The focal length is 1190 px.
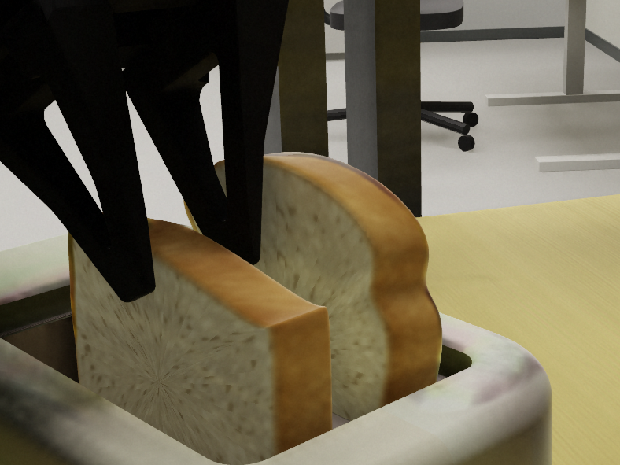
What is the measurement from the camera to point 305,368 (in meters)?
0.300

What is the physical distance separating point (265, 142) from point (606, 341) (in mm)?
472

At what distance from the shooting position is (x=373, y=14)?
107.5 centimetres

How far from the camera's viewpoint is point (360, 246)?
0.314m

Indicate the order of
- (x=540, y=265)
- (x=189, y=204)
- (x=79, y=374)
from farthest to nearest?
(x=540, y=265) → (x=79, y=374) → (x=189, y=204)

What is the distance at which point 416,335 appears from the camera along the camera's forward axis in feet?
1.049

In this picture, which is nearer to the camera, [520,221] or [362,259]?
[362,259]

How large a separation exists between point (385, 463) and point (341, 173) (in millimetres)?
88

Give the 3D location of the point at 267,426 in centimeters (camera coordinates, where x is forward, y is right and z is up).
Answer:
(30.1, -1.1, -4.9)

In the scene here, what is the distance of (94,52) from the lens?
29.3 cm

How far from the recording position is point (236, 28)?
1.050ft

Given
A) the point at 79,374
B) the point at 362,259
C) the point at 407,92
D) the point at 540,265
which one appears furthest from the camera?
the point at 407,92

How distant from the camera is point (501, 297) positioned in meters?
0.810

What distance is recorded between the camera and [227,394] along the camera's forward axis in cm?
31.2

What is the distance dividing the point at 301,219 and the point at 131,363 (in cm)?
6.7

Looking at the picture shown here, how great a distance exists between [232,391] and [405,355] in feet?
0.155

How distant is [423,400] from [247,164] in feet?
0.262

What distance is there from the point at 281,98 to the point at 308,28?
67mm

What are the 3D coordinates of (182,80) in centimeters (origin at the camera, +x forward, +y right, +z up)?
(35.1, -3.8, 4.5)

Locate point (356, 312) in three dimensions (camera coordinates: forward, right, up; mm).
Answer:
(322, 13, -22)

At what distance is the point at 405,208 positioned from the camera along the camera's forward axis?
1.067 feet

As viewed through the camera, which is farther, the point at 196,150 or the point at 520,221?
the point at 520,221

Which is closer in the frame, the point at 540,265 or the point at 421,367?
the point at 421,367
